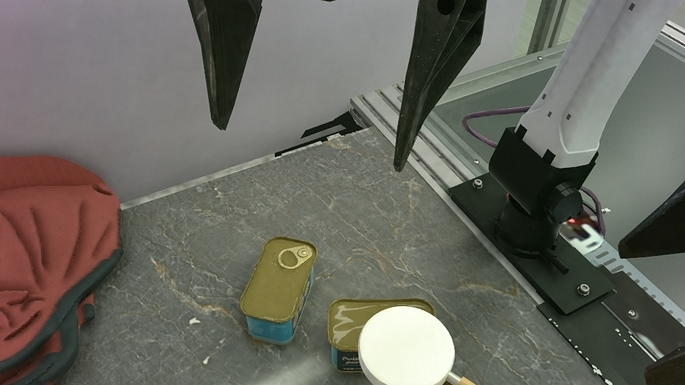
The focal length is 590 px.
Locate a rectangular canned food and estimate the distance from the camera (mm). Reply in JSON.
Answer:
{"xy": [282, 301], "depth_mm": 555}

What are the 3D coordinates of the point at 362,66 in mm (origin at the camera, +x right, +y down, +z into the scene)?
(29, -176, 828)

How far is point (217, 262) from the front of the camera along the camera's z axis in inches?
25.44

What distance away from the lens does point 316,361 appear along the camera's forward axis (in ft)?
1.853

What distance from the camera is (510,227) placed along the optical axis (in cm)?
63.4

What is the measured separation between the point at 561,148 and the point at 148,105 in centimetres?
46.1

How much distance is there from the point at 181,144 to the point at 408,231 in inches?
12.23

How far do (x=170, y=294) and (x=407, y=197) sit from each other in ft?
0.974

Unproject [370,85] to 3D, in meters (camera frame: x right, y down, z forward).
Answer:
(0.040, -0.156, 0.858)

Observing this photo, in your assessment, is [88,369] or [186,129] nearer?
[88,369]

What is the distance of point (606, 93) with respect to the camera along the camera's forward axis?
503 mm

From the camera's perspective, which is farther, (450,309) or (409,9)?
(409,9)

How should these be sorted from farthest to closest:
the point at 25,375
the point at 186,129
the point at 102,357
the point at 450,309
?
1. the point at 186,129
2. the point at 450,309
3. the point at 102,357
4. the point at 25,375

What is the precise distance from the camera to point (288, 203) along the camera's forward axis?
0.710m

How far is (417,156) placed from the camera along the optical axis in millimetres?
781

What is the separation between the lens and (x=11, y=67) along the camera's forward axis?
0.591 meters

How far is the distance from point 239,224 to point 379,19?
33.3cm

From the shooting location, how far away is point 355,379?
1.814 ft
